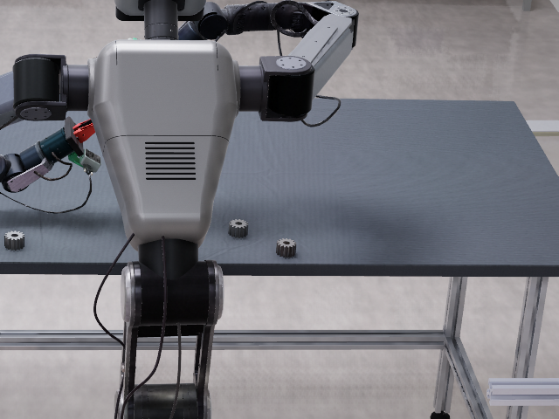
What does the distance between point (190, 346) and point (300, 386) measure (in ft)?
1.493

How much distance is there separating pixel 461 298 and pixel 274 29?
121.7 centimetres

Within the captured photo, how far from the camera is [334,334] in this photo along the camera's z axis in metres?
4.991

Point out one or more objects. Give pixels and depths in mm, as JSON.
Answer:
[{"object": "metal gear", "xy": [287, 251], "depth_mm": 4013}]

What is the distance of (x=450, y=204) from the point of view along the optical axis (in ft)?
14.142

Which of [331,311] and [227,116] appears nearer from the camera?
[227,116]

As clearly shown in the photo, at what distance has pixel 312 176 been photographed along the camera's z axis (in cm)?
439.1

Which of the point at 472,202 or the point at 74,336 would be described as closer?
the point at 472,202

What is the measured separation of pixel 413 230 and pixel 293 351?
1.326 meters

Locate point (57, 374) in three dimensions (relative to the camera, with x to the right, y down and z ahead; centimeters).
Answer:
(-61.5, 45.8, 522.2)

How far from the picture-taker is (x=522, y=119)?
4.785m

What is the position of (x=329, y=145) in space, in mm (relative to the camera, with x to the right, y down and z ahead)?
(121, -155, 4556)

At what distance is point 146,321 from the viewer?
139.33 inches

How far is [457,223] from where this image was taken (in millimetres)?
4229

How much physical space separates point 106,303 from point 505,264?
1837mm

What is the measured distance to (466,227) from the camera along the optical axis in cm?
421.3

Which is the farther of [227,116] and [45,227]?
[45,227]

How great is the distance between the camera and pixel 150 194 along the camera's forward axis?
351.9 centimetres
